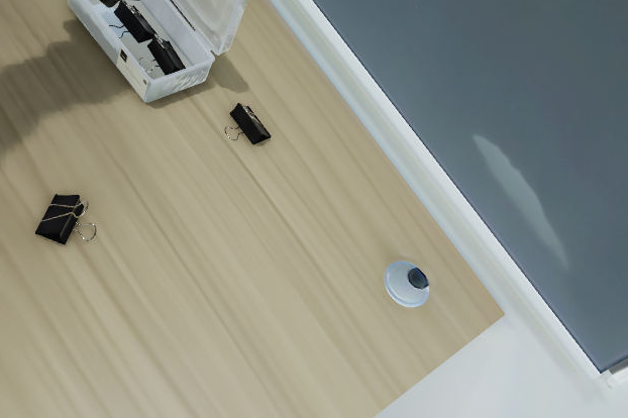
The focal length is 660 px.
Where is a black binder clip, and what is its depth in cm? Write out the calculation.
Location: (250, 128)
Edges: (231, 112), (255, 144)
Apparent size = sqrt((255 - 231)^2 + (144 - 112)^2) = 40 px
Real size: about 5.0 cm
Depth = focal length * real size / apparent size = 660 * 5.0 / 40 = 82.5 cm
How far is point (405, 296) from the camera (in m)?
0.82
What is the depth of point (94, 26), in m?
0.77
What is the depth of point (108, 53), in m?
0.78
